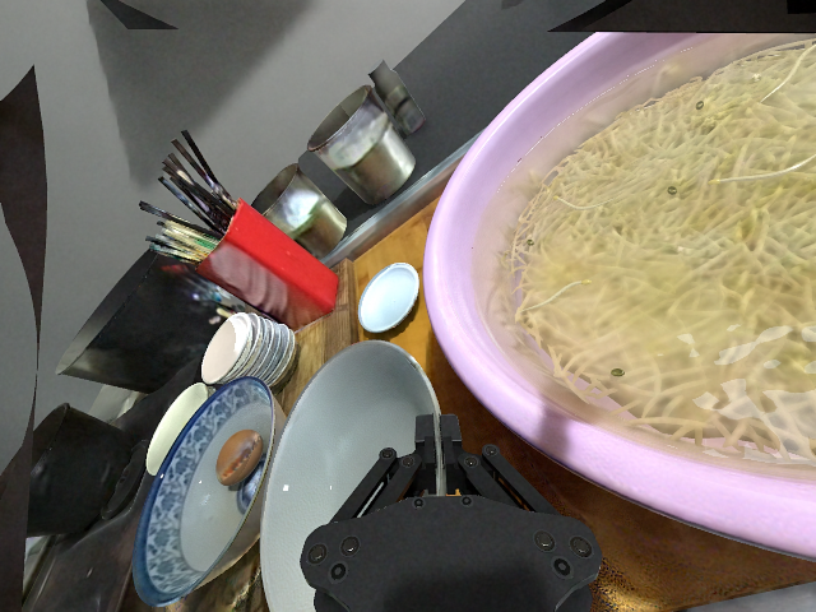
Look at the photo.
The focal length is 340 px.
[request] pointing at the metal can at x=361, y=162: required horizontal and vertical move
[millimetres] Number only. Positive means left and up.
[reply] [92, 116]
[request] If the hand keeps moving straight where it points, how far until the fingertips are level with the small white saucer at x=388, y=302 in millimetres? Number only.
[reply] 261
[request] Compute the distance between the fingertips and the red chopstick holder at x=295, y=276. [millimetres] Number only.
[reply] 330
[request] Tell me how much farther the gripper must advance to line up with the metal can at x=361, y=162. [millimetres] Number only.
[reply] 397
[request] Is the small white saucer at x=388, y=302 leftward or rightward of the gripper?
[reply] left
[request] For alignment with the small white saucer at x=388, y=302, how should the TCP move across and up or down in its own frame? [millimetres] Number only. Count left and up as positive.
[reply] [46, -48]
